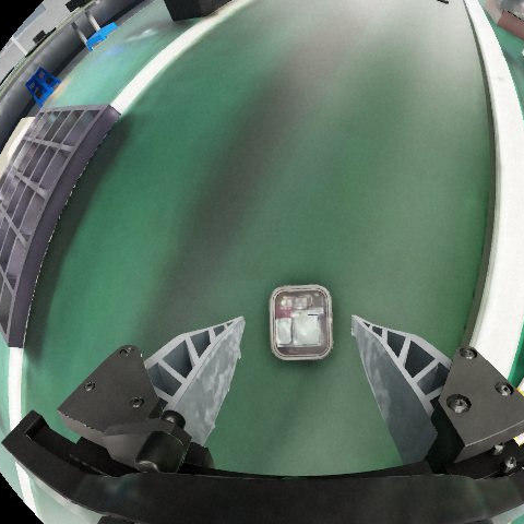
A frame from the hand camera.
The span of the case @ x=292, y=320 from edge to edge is 1.4 inches.
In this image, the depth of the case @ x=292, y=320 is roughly 5.6 inches.
